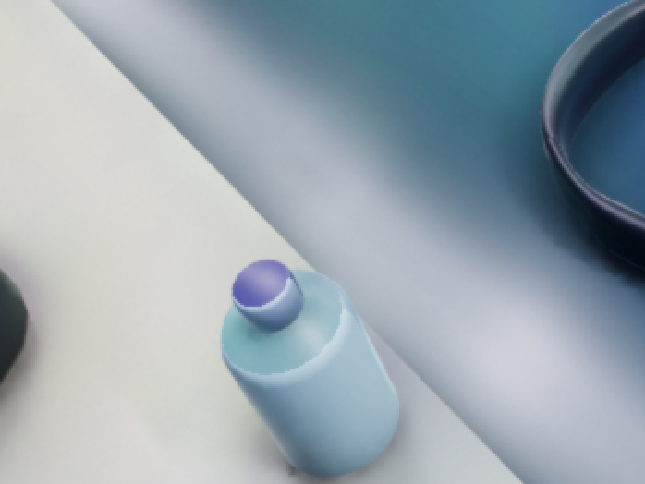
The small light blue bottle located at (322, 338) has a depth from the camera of 0.471 m.
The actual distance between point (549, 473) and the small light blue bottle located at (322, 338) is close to 0.104 m.
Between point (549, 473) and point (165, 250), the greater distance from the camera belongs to point (165, 250).
